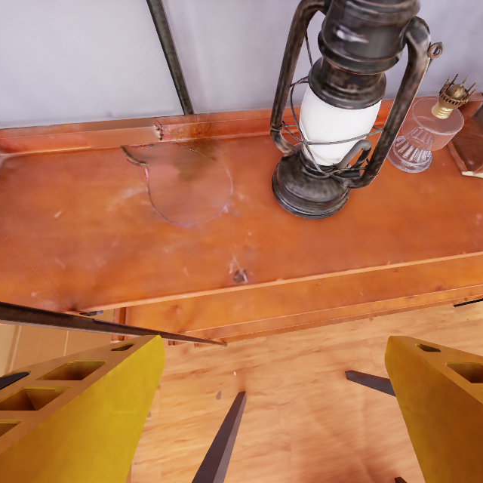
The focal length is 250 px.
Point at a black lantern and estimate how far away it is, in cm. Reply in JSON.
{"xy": [337, 93], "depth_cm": 20.8}
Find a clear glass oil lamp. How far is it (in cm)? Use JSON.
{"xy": [422, 131], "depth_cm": 32.7}
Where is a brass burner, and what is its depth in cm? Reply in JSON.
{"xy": [454, 96], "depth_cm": 29.8}
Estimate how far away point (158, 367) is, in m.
0.092
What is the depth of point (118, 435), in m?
0.069
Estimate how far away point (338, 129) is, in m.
0.230
